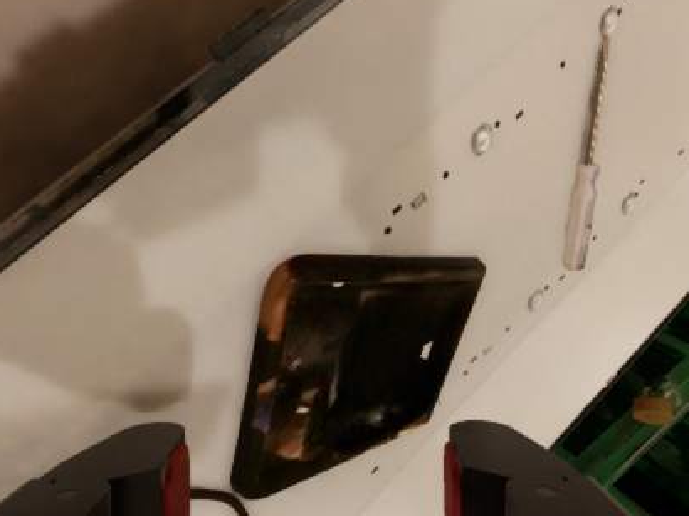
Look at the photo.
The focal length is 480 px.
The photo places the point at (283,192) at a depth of 22.0 cm.
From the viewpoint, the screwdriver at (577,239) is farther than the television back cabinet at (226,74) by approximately 19.9 cm.
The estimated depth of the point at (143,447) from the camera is 16.8 cm.
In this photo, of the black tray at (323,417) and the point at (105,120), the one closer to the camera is the point at (105,120).
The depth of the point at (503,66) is 28.1 cm.
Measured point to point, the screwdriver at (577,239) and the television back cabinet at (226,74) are 29.6 cm apart.
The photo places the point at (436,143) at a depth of 27.3 cm.
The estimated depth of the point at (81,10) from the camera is 20.7 cm.
